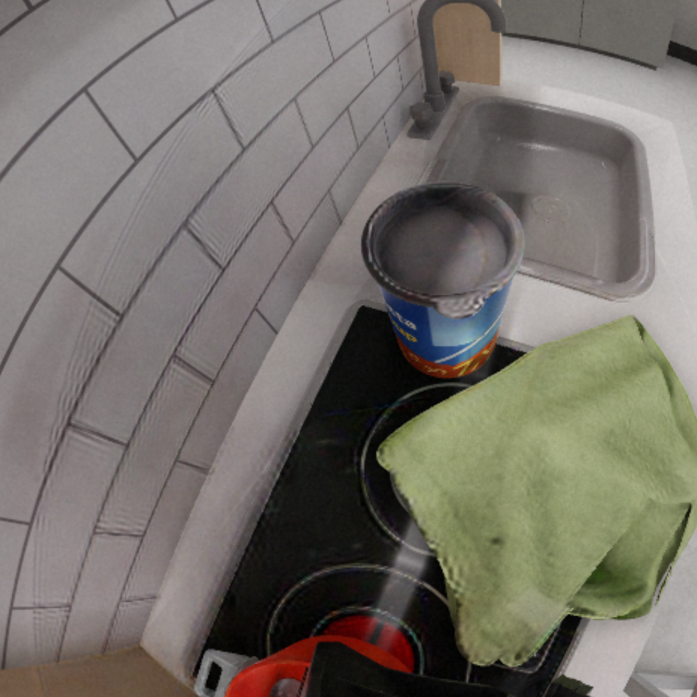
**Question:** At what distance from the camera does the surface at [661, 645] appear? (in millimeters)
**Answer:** 386

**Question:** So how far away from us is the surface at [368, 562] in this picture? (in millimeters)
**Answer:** 170

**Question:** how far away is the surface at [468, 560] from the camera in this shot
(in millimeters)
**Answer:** 152

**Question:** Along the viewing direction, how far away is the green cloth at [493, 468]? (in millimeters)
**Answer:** 164

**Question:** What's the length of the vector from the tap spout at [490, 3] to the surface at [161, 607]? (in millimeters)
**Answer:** 497

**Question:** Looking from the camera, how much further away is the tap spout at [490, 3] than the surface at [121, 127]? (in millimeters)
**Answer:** 92

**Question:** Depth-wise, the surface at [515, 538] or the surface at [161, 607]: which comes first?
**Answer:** surface at [515, 538]

